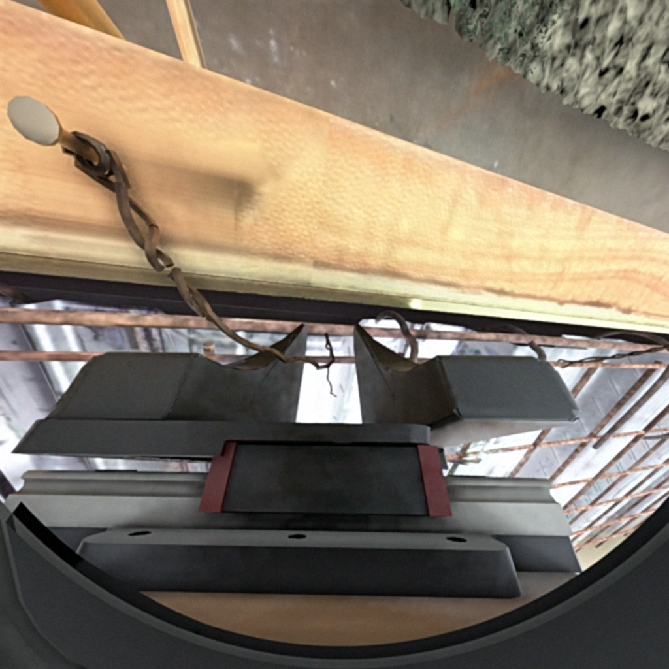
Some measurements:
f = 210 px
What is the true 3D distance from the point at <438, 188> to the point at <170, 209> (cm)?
7.8 centimetres
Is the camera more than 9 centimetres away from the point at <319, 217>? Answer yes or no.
No
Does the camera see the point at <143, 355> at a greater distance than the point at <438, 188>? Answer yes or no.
No
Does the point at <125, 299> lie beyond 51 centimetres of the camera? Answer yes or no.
No
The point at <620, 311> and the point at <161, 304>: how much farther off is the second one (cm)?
15.5 centimetres
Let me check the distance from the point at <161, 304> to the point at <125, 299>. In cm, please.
3.6 centimetres
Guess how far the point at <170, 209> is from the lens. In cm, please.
5.5 centimetres
